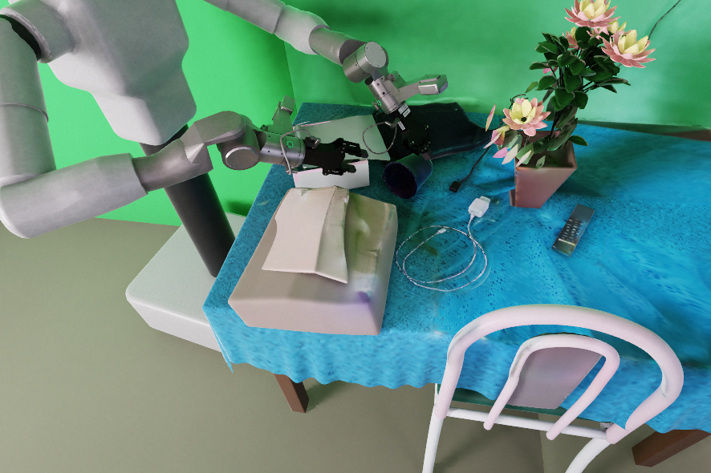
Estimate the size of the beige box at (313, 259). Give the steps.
Physical size ≈ 31.1 cm
Edge pixels: (302, 331), (326, 186)
Size in the image = √((326 - 302)² + (331 - 186)²) = 147 px
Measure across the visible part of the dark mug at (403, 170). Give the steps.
Physical size ≈ 9.1 cm
Edge pixels: (393, 162), (421, 185)
Size in the image = √((421 - 393)² + (185 - 162)²) = 36 px
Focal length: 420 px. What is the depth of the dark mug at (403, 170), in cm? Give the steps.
Distance = focal length · physical size / size in the image = 420 · 9.1 / 36 = 106.2 cm
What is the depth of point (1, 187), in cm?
62.6
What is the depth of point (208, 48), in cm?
131.8
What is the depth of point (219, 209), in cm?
131.7
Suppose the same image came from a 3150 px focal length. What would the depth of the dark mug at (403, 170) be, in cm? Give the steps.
Distance = focal length · physical size / size in the image = 3150 · 9.1 / 36 = 796.2 cm
